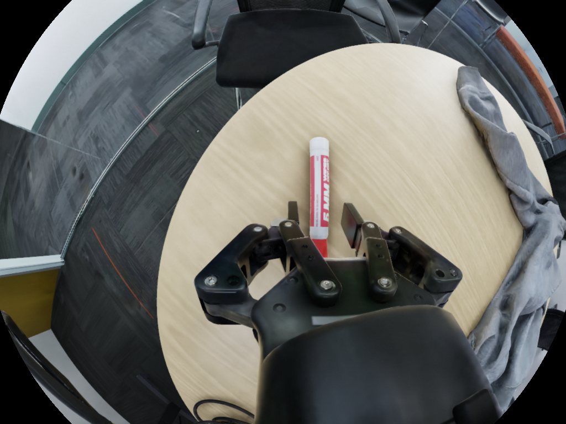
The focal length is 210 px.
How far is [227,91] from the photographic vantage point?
38.83 inches

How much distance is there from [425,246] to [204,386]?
28.3 cm

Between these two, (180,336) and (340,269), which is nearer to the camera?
(340,269)

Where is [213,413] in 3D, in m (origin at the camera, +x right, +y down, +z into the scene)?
(-0.096, 0.280, 0.177)

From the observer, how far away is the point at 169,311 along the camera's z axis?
7.39 inches

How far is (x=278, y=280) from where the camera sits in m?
0.190

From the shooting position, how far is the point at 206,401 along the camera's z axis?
17.1cm

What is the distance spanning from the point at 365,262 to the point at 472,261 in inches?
9.19

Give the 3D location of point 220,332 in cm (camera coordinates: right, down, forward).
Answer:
(-6.7, 12.8, 18.6)

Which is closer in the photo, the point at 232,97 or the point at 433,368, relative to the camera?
the point at 433,368

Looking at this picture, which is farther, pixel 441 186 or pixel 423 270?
pixel 441 186

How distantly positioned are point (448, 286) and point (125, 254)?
1.320m

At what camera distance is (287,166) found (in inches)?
7.74

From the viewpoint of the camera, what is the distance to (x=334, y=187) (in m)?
0.195

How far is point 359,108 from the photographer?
0.657 feet

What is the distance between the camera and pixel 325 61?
0.205m

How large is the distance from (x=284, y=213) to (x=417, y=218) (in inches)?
5.68
